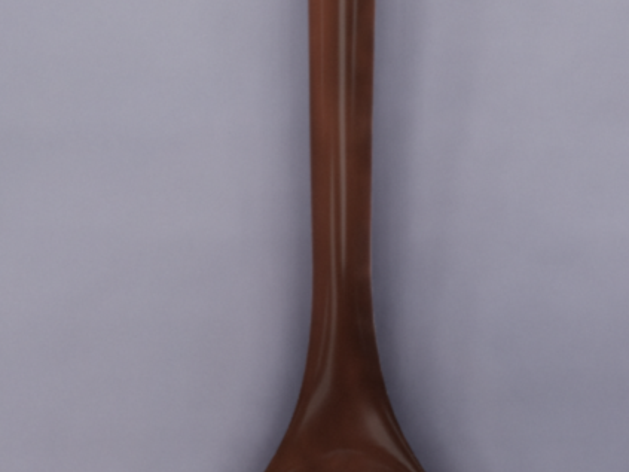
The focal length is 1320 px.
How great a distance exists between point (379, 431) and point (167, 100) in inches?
2.40

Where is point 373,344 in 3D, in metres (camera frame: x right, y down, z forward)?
(0.009, 0.016, 0.191)

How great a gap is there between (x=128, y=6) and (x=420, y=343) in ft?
0.225

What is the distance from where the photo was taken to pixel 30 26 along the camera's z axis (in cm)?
21.1

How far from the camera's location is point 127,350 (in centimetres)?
20.3

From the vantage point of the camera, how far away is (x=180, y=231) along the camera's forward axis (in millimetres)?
205

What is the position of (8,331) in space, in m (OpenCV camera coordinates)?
(-0.047, 0.015, 0.205)

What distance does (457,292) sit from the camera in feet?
0.661

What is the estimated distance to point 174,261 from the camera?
8.06 inches

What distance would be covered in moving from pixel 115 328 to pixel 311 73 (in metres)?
0.049

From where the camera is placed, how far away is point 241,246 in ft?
0.671

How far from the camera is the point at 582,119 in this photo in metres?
0.204

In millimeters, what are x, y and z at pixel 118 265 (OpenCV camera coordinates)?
(-30, 5, 205)

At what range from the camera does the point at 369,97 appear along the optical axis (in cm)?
19.0

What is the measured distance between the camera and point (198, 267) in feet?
0.671
